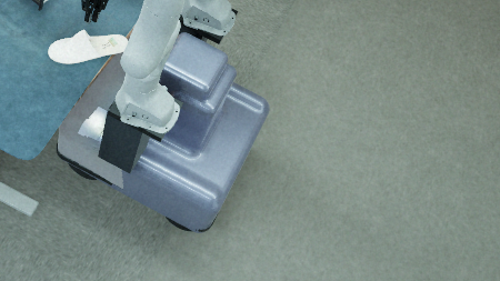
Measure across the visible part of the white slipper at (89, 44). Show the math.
True span ≈ 28.0 cm
Endpoints: (48, 54), (123, 36)
Apparent span = √((123 - 48)² + (54 - 36)²) = 77 px
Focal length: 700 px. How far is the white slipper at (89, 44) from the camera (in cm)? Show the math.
Distance = focal length × true span / apparent span = 700 × 28.0 / 77 = 254.5 cm
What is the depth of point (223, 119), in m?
2.91
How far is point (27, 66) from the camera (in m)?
2.42
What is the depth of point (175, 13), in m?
1.94
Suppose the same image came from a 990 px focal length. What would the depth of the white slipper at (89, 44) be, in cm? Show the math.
Distance = focal length × true span / apparent span = 990 × 28.0 / 77 = 360.0 cm
